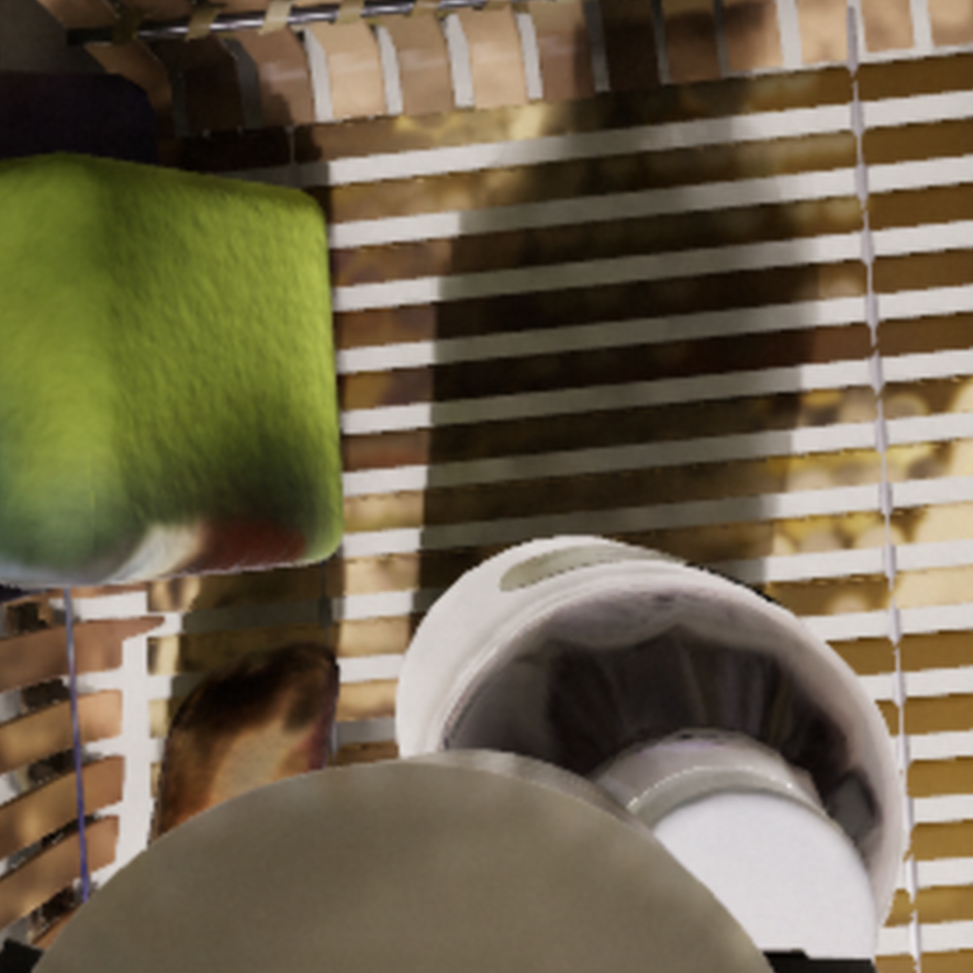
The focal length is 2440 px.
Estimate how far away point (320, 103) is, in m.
0.46
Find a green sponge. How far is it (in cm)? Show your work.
Location: (103, 372)
Edges: (138, 165), (164, 577)
Span in pixels = sqrt((164 - 138)**2 + (577 - 165)**2) = 413 px
Physical span ~ 6.6 cm
Distance = focal length * physical span / span in pixels = 2440 * 6.6 / 413 = 39.0 cm
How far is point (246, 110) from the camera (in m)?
0.46
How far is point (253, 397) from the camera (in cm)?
41.4
